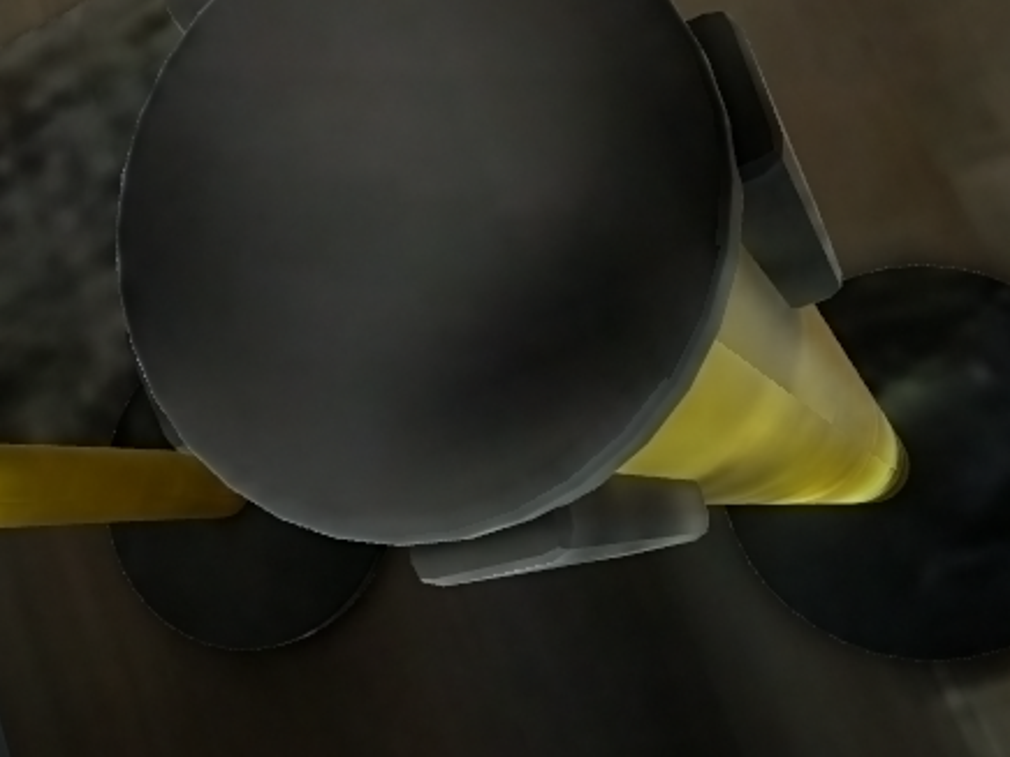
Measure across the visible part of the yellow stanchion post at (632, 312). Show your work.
Physical size ≈ 5.7 cm
Opposite edges: (578, 562), (698, 16)
Size in pixels = √((698 − 578)² + (562 − 16)²) = 559 px
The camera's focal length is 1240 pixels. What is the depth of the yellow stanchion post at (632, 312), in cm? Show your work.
Depth = focal length × physical size ÷ size in pixels = 1240 × 5.7 ÷ 559 = 12.6 cm
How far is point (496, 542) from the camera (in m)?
0.12
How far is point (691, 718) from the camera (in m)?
1.06
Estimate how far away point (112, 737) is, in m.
1.26
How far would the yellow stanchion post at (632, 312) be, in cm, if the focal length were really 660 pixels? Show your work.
Depth = focal length × physical size ÷ size in pixels = 660 × 5.7 ÷ 559 = 6.7 cm
